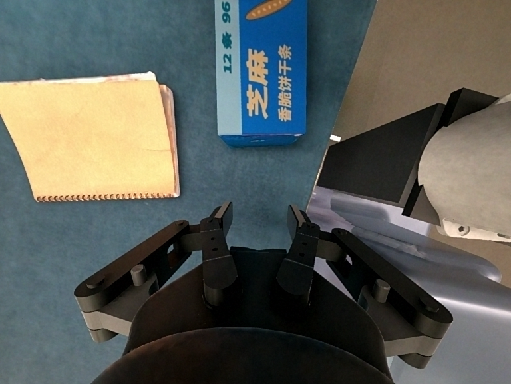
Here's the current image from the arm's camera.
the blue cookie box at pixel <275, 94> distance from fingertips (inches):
4.9
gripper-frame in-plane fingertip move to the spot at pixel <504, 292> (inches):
right by 13.6 and down by 5.3
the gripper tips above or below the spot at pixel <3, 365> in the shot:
above
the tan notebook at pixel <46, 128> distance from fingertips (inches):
11.6
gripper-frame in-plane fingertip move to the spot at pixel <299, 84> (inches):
right by 1.5 and up by 4.9
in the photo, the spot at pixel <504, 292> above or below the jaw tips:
below
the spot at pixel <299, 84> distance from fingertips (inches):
5.5
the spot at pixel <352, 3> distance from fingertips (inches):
11.2
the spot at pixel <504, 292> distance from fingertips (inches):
14.7
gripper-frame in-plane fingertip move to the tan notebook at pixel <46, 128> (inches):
left by 10.8 and up by 3.3
